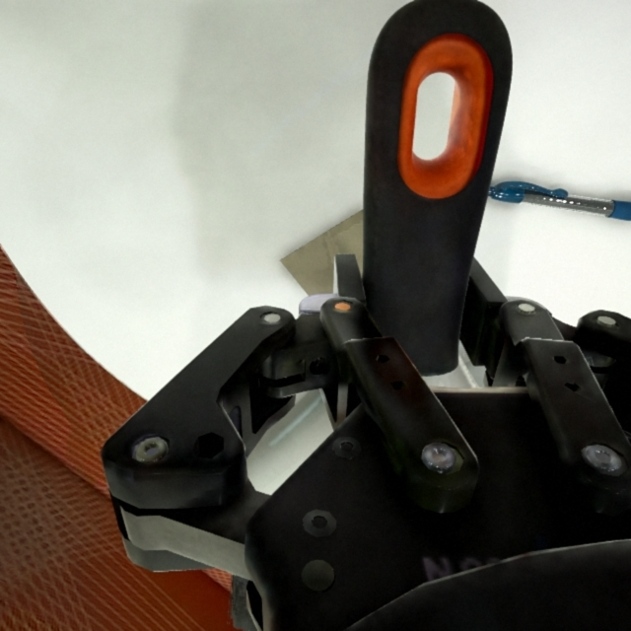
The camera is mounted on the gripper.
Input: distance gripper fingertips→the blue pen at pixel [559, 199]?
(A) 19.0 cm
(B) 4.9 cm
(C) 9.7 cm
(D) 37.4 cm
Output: A
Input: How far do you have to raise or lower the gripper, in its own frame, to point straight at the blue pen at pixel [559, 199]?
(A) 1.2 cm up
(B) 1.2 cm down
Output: B
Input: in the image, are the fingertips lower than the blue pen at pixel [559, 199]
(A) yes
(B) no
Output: A
